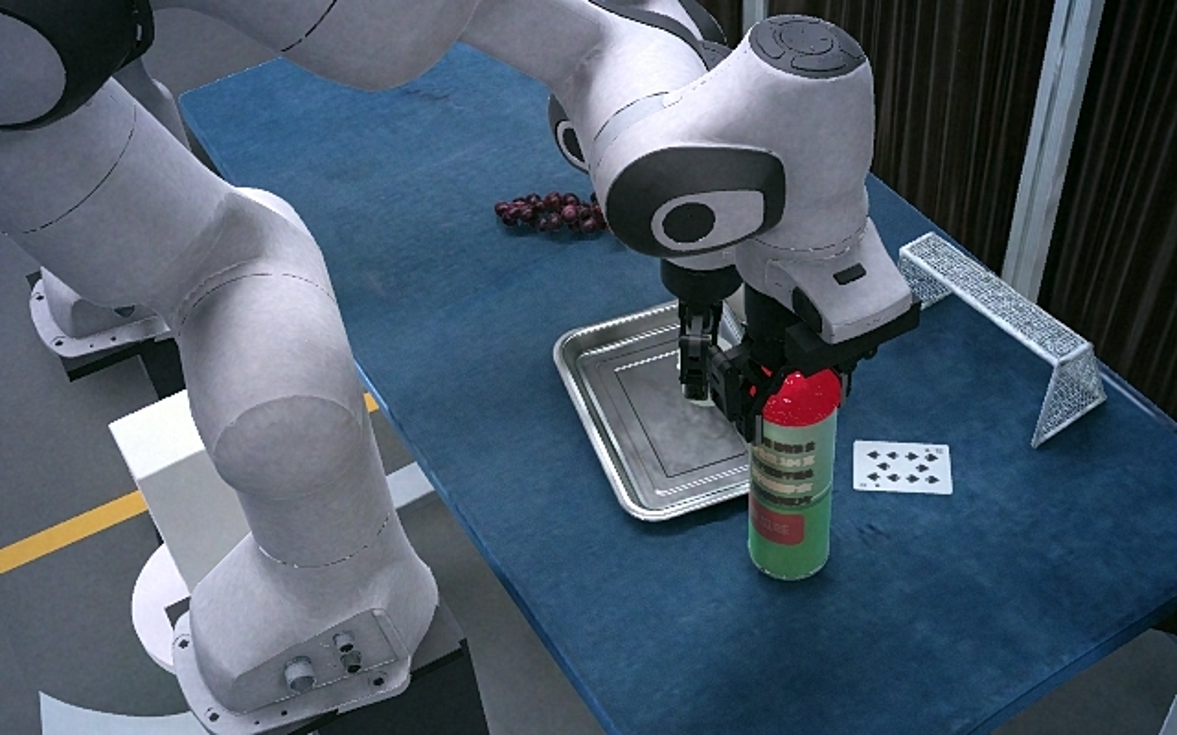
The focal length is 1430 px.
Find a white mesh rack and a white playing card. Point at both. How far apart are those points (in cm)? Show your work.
White mesh rack: at (1084, 375), depth ≈ 131.9 cm
White playing card: at (907, 467), depth ≈ 128.6 cm
Gap in the image plane ≈ 18.9 cm
Depth gap = 131.9 − 128.6 = 3.3 cm
Distance = √(gap in the image plane² + depth gap²) = √(18.9² + 3.3²) = 19.2 cm
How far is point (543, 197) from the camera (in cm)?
158.8
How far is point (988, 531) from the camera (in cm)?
123.4
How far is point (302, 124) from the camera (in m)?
1.715
